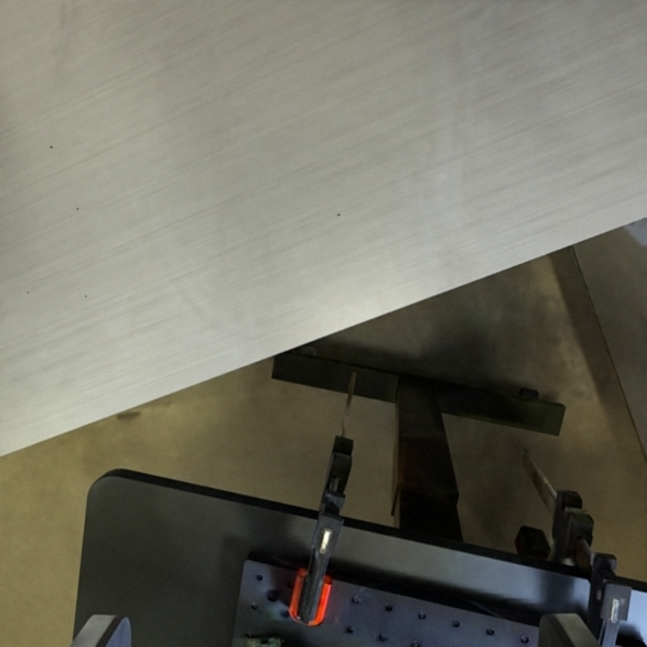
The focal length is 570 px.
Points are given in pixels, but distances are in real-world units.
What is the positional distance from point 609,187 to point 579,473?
1122 millimetres

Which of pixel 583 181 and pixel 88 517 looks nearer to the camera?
pixel 583 181

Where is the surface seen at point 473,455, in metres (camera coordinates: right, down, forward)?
(0.353, 0.311, 1.337)

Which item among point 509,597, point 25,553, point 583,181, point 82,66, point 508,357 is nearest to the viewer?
point 583,181

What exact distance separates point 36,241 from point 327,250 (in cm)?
21.4

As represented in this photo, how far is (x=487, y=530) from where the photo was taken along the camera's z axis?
135.9 centimetres

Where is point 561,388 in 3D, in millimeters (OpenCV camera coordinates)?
(538, 148, 1287)

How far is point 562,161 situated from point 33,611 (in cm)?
177.8

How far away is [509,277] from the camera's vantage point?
1.266 meters

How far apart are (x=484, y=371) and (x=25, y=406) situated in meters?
1.055

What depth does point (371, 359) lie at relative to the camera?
4.383 feet

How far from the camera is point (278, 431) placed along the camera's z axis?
1394 mm

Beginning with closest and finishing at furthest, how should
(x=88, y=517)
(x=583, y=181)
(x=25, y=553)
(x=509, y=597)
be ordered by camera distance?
(x=583, y=181) → (x=509, y=597) → (x=88, y=517) → (x=25, y=553)

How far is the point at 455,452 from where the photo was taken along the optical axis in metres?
1.341

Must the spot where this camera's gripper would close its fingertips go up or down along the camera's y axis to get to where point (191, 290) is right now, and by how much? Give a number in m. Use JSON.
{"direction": "up", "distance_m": 0.091}

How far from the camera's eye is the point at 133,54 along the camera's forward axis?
385 mm

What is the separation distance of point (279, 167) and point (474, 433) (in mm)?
1082

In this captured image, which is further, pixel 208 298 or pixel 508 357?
pixel 508 357

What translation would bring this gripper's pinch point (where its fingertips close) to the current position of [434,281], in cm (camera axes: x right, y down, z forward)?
(7.2, -9.6, 24.8)

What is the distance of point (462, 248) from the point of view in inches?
14.75

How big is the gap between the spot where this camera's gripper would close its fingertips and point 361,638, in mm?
353

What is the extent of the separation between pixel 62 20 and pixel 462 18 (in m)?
0.267

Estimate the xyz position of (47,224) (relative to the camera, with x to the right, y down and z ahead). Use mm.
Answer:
(-199, -72, 412)

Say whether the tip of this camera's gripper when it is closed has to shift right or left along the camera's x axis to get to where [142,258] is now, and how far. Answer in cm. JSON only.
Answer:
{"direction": "left", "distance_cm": 13.1}

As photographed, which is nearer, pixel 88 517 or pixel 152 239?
pixel 152 239

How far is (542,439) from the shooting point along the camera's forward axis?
1309 millimetres

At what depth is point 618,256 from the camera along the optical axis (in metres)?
0.912
